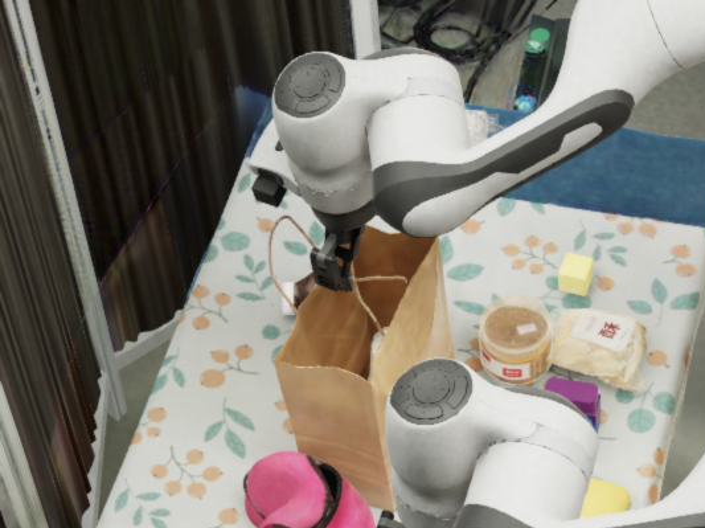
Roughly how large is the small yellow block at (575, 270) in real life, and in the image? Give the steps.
Physical size ≈ 4.5 cm
Opposite edges: (570, 292), (580, 255)
Apparent size = √((580 − 570)² + (292 − 255)²) = 38 px
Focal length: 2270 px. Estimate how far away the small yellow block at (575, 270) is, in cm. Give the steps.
Distance = focal length × physical size / apparent size = 2270 × 4.5 / 38 = 268.8 cm
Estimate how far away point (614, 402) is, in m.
2.623
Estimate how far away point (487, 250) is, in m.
2.769
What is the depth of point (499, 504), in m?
1.847
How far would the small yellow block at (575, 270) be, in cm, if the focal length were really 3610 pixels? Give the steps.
Distance = focal length × physical size / apparent size = 3610 × 4.5 / 38 = 427.5 cm
